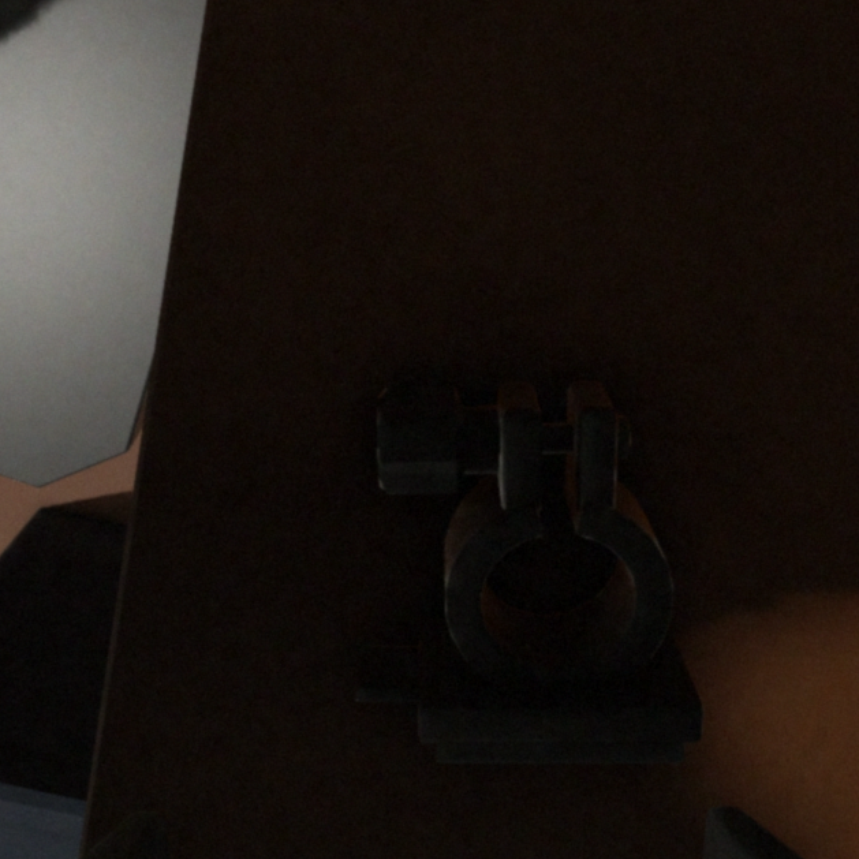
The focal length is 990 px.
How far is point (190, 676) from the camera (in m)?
0.145
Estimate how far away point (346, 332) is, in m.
0.121
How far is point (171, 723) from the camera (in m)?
0.149
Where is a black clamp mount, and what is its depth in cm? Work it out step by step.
Position in the image: (623, 687)
Endpoints: (529, 385), (529, 763)
Size in pixels = 763 - 385 = 378 px
Actual size: about 4.6 cm
Depth = focal length * actual size / size in pixels = 990 * 4.6 / 378 = 12.0 cm
